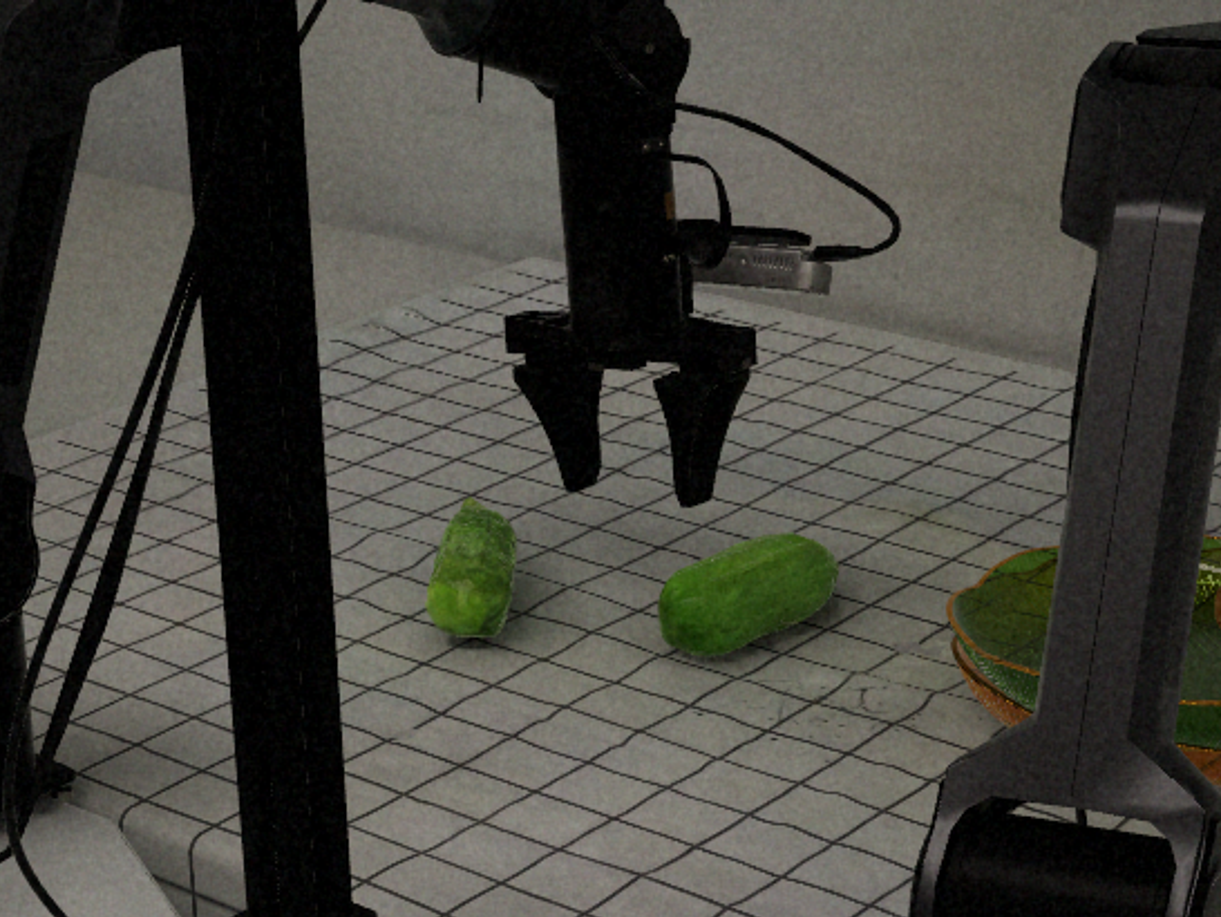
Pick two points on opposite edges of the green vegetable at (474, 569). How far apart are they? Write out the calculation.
True span ≈ 4.4 cm
Opposite edges: (434, 559), (514, 579)
Span in pixels = sqrt((514 - 434)^2 + (579 - 559)^2) = 82 px
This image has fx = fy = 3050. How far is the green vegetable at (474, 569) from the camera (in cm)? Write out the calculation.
Depth = focal length * true span / span in pixels = 3050 * 4.4 / 82 = 163.7 cm
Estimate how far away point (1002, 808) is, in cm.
105.8
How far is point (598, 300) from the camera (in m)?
1.521
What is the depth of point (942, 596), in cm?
163.1
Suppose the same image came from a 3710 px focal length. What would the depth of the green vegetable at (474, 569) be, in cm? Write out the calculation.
Depth = focal length * true span / span in pixels = 3710 * 4.4 / 82 = 199.1 cm
